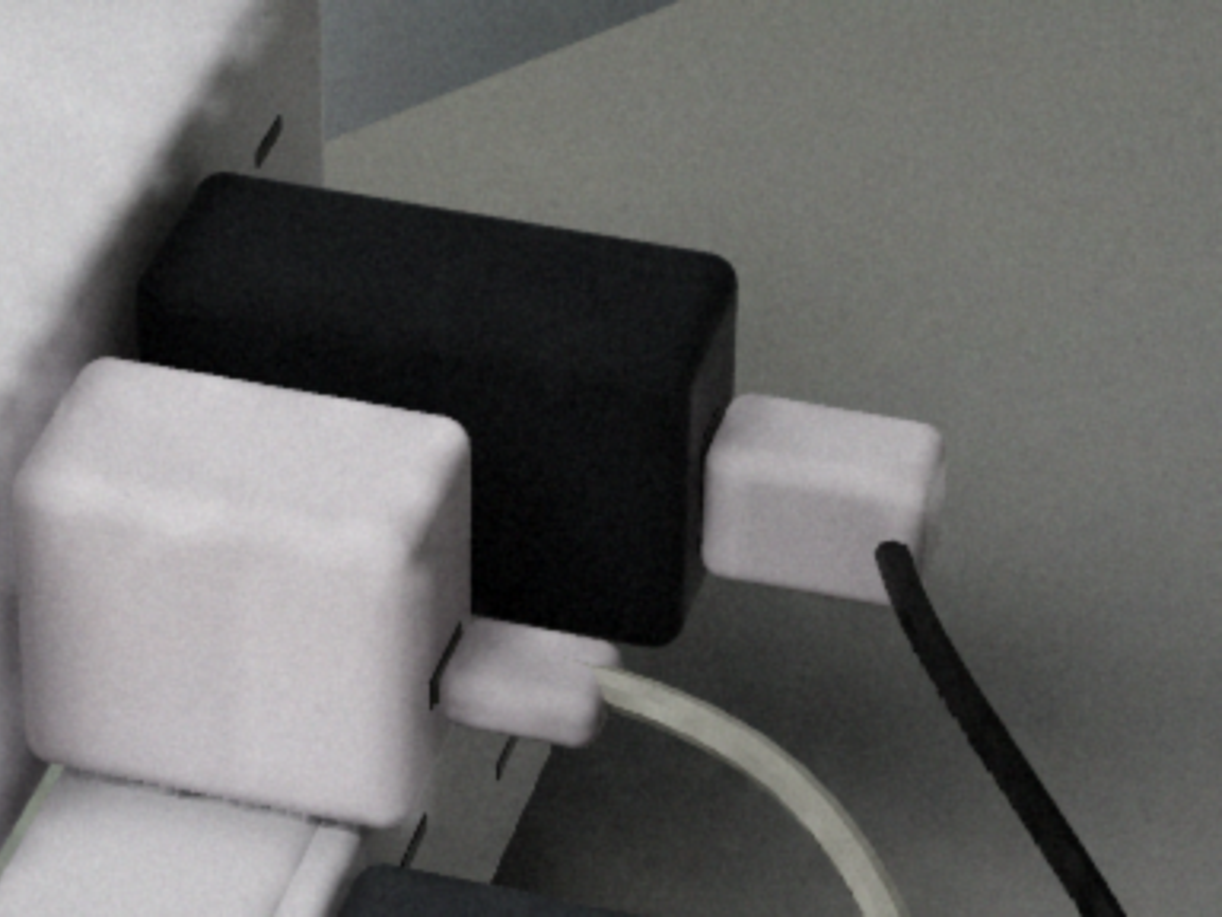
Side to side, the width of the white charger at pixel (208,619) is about 40 millimetres.
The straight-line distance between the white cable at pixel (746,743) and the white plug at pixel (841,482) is 31 millimetres.
